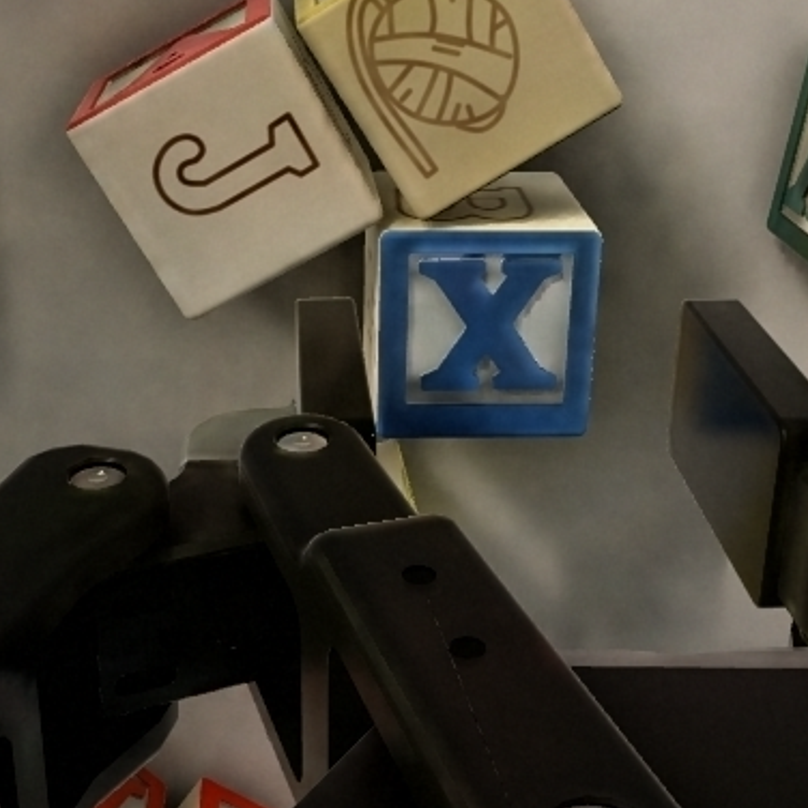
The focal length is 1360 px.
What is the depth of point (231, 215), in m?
0.175
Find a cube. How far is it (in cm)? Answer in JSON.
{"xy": [213, 127], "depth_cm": 17.0}
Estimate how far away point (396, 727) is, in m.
0.084
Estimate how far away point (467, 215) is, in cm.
18.3
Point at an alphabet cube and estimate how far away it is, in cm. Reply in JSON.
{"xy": [422, 29], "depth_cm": 16.7}
